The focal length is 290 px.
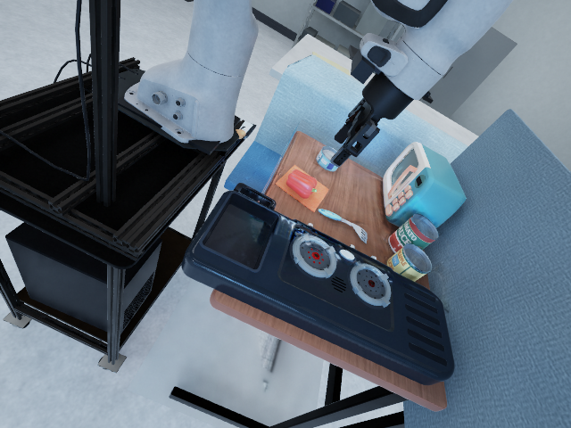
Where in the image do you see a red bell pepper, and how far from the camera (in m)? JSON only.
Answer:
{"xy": [300, 182], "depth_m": 0.627}

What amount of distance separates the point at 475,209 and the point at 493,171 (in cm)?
9.4

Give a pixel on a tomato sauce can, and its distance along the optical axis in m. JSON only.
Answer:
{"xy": [421, 226], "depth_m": 0.642}

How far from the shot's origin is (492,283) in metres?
0.511

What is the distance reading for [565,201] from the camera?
46.1 cm

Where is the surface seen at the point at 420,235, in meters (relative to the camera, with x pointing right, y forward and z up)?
(0.283, 0.612, -0.046)

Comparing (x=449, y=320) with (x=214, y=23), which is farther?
(x=449, y=320)

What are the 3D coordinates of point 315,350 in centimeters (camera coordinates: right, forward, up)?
(4.5, 44.0, -20.6)

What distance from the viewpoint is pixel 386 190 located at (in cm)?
80.0

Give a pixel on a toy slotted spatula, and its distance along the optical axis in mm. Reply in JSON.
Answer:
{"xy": [339, 218], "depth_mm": 641}

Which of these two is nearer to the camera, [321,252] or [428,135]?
[321,252]

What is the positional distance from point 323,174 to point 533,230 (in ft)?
1.425

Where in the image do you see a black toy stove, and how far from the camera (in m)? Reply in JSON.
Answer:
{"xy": [286, 285], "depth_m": 0.435}

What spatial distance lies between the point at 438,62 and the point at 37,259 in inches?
33.30

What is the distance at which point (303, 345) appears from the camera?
0.438m

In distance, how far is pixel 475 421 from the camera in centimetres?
43.1

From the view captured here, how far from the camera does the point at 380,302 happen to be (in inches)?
19.08

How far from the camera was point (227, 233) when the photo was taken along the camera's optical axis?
0.488 m

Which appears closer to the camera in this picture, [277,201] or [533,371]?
[533,371]

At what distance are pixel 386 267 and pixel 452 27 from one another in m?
0.389

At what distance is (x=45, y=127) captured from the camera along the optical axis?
505mm
